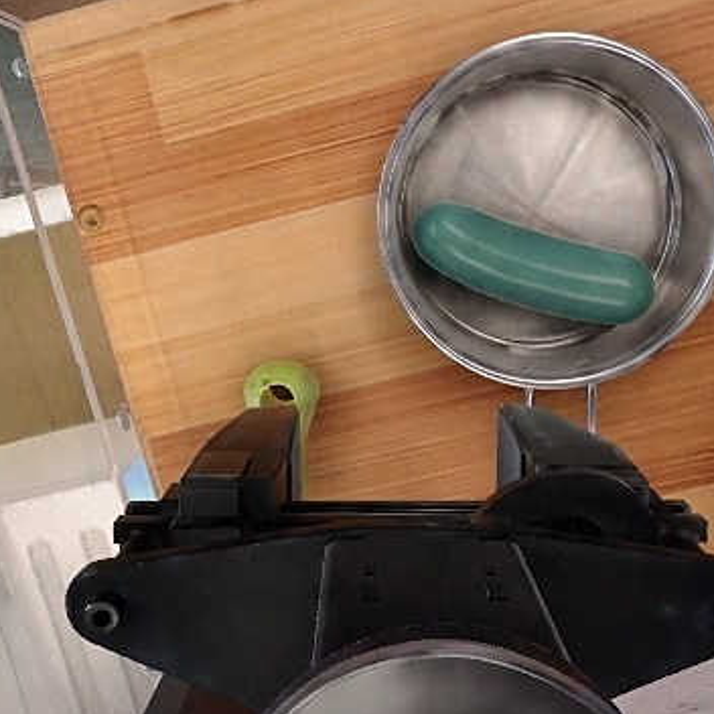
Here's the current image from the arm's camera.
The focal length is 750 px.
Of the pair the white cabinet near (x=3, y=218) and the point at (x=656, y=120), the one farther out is the white cabinet near (x=3, y=218).
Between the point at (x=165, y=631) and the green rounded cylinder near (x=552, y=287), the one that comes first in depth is the point at (x=165, y=631).
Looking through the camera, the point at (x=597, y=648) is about 11.4 cm away.
